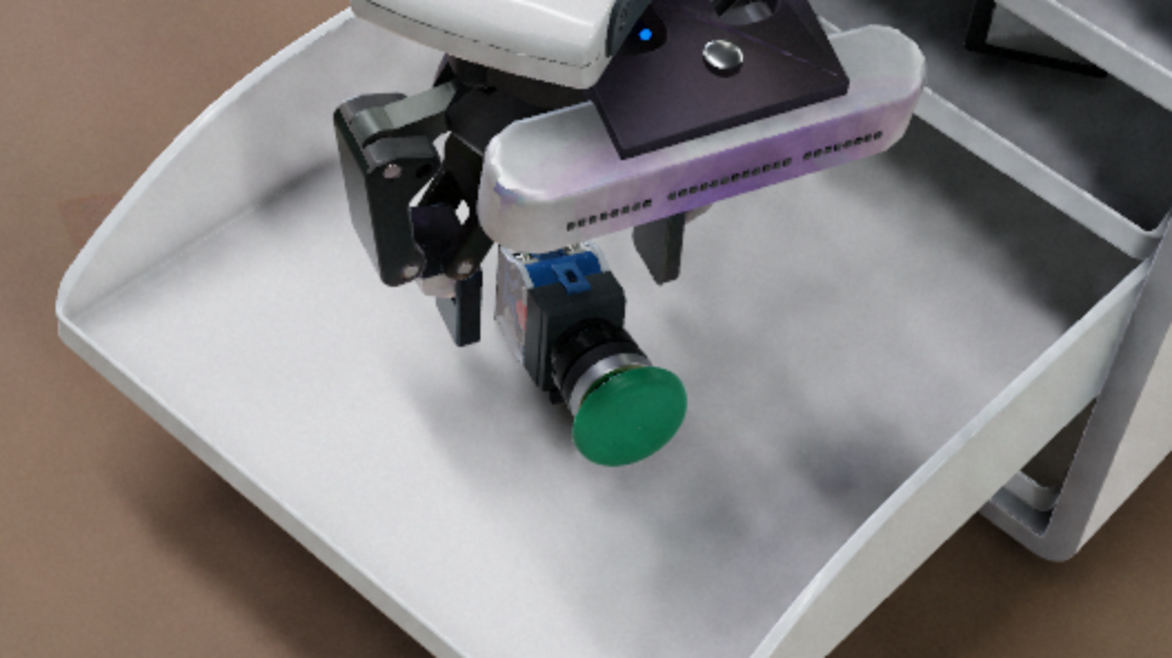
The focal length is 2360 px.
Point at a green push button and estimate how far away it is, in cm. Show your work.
Pixel: (621, 401)
Endpoints: (530, 377), (624, 320)
Span in the image = √((624 − 530)² + (377 − 320)²) = 110 px
True span ≈ 3.6 cm
Distance = focal length × true span ÷ span in the image = 2360 × 3.6 ÷ 110 = 77.2 cm
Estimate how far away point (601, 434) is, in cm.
72.2
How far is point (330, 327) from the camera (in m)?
0.77
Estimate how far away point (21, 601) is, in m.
0.78
